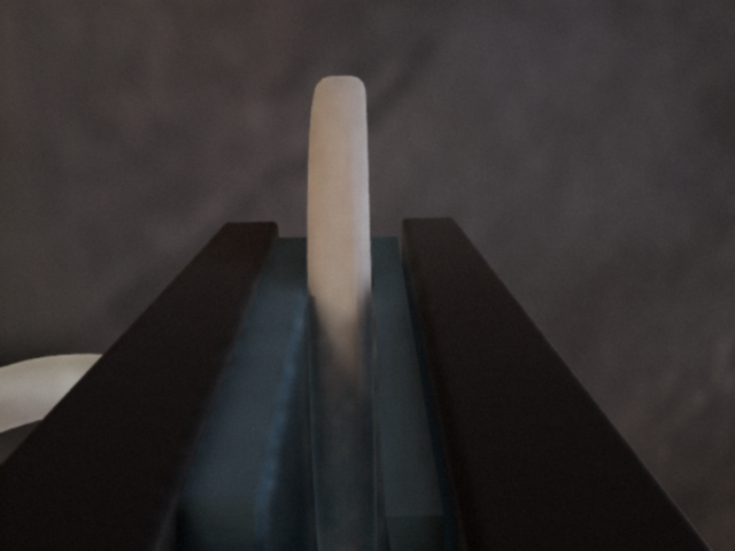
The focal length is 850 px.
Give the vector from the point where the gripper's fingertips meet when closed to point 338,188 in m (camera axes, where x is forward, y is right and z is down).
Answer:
(-0.016, 0.000, -0.016)

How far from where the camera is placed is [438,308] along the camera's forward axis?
46 mm

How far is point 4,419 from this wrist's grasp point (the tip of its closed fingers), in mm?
131

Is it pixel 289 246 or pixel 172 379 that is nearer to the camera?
pixel 172 379

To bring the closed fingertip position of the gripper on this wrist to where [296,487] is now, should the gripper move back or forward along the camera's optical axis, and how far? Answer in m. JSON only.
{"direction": "back", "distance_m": 0.027}

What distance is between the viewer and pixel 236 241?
6.0 cm

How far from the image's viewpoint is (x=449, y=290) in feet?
0.160

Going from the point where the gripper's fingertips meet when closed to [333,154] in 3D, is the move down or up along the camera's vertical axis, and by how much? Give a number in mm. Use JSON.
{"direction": "up", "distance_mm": 18}

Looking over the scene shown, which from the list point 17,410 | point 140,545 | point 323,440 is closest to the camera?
point 140,545

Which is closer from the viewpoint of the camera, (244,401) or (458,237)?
(244,401)

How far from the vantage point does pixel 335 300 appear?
52mm

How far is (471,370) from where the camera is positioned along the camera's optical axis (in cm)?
3.8

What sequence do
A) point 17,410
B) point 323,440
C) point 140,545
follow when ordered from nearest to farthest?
point 140,545, point 323,440, point 17,410

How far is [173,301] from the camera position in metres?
0.048

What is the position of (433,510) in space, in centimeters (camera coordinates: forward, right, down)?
(3.0, 0.2, 0.8)

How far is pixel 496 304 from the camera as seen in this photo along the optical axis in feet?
0.152

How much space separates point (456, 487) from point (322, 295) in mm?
25

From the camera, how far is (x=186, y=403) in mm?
35

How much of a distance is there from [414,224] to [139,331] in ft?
0.086

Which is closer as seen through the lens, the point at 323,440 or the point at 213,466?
the point at 213,466

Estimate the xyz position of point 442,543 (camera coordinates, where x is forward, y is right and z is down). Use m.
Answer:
(0.029, 0.003, 0.009)

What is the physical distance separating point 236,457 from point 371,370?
2.1 cm

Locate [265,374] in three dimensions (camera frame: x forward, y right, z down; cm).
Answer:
(4.0, -0.5, 0.5)

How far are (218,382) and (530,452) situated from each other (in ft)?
0.049

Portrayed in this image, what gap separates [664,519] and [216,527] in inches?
0.58

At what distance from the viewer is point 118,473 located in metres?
0.030

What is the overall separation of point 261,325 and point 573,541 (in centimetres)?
2.5
